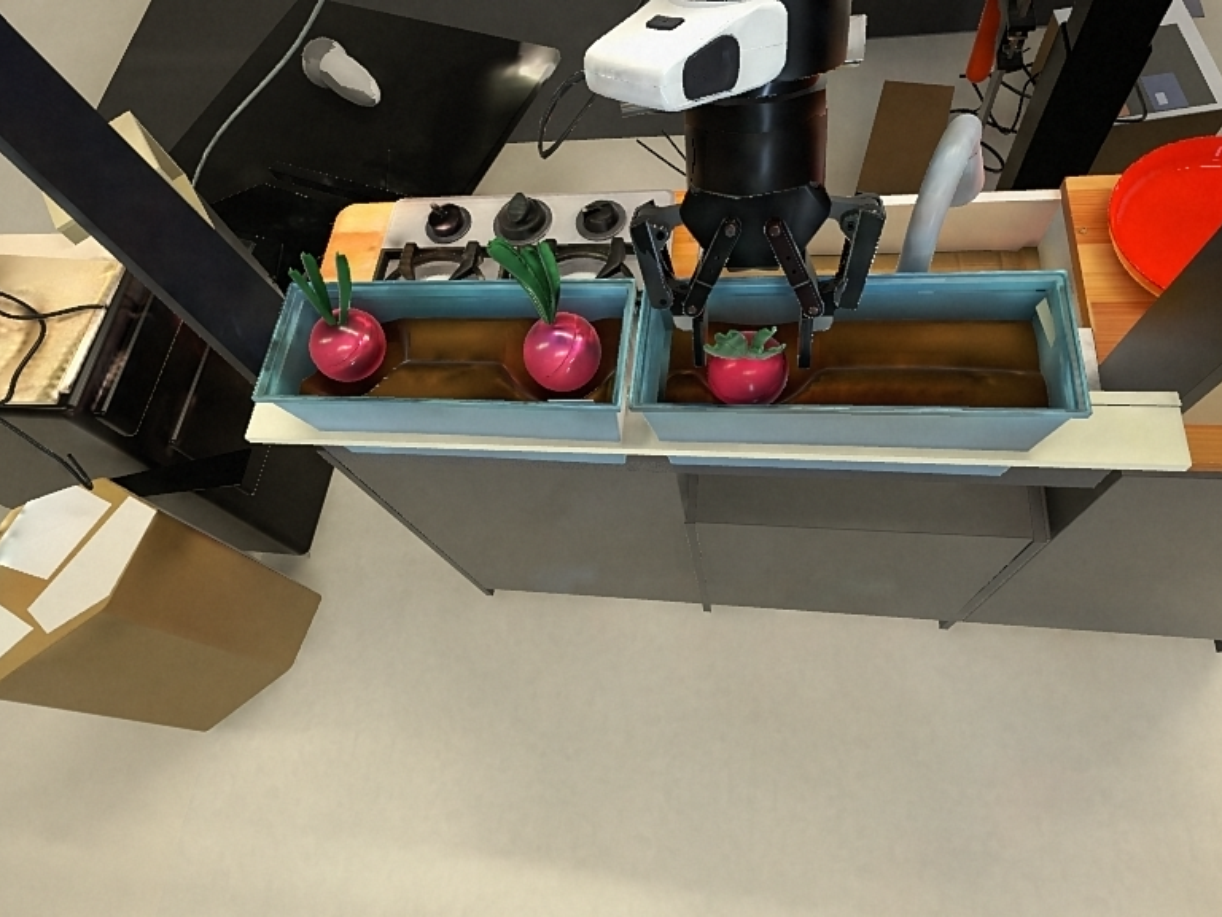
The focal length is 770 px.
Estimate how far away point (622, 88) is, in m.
0.352
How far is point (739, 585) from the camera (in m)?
0.990
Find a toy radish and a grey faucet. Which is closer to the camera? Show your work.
Toy radish: at (548, 354), depth: about 51.3 cm
Grey faucet: at (955, 159), depth: about 45.9 cm
Depths: 45.9 < 51.3
Closer to the camera: grey faucet
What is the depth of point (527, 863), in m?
1.052
